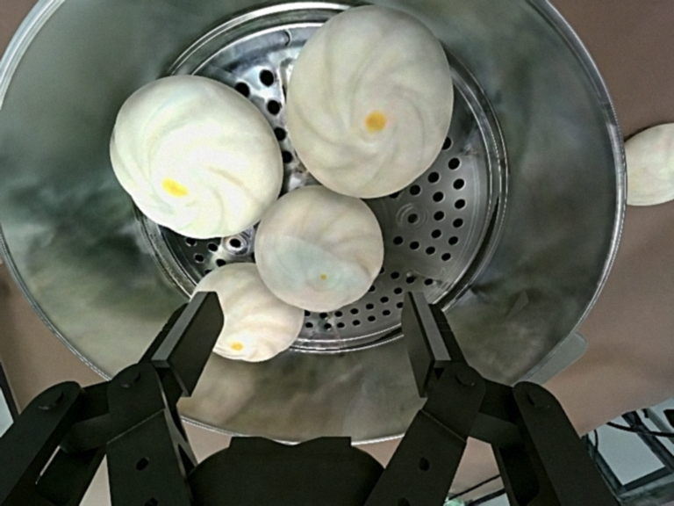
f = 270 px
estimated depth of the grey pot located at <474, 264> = 7.8 in
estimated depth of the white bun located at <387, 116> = 4.1 in
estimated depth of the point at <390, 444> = 24.3 in
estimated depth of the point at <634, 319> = 16.3 in
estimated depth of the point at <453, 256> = 7.8 in
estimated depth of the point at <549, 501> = 2.4 in
